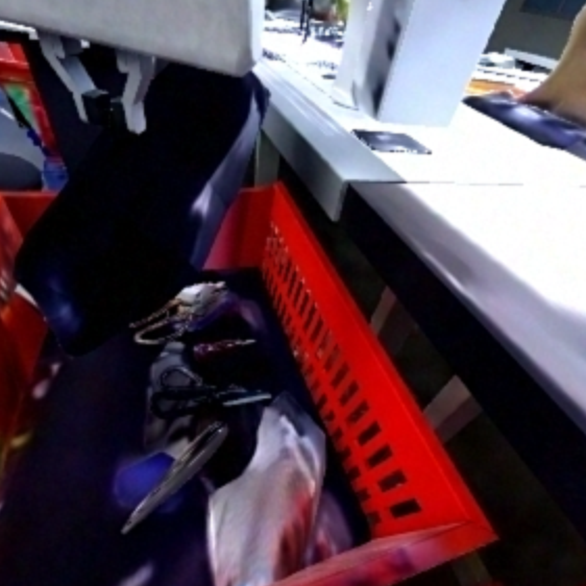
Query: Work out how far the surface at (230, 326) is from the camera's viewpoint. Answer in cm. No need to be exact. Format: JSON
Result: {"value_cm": 59}
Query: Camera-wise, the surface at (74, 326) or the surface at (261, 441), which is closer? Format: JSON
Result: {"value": "surface at (74, 326)"}
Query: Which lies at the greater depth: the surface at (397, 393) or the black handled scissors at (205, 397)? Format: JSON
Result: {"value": "black handled scissors at (205, 397)"}
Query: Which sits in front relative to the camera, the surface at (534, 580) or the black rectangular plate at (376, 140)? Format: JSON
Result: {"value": "black rectangular plate at (376, 140)"}
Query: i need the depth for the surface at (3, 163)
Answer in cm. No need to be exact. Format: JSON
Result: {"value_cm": 91}
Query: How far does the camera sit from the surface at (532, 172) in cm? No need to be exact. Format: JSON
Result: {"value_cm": 44}
